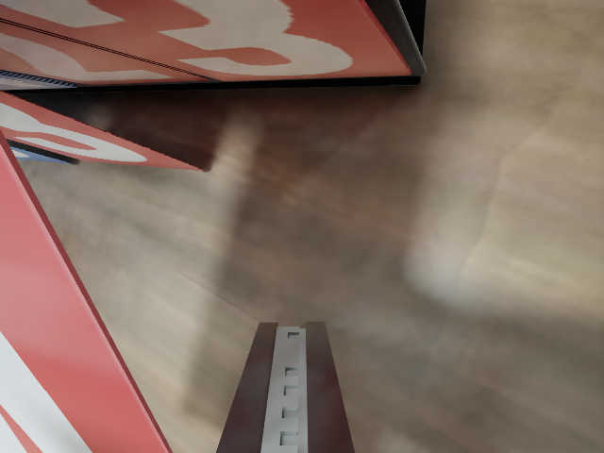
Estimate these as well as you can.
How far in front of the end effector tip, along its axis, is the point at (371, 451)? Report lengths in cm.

Estimated 4.3 centimetres.

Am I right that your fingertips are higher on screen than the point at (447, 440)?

Yes.

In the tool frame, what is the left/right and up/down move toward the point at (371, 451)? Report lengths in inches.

Go 1.0 inches right and 2.6 inches down.

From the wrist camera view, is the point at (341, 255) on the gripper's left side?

no

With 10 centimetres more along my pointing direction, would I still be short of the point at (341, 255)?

no

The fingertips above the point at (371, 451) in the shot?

Yes.

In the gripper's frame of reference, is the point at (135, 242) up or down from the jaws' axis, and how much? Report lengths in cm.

Shift 1.2 centimetres down.

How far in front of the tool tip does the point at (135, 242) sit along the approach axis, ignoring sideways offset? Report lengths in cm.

Still 11.3 centimetres.

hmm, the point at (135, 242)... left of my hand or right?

For the point at (135, 242), it's left.

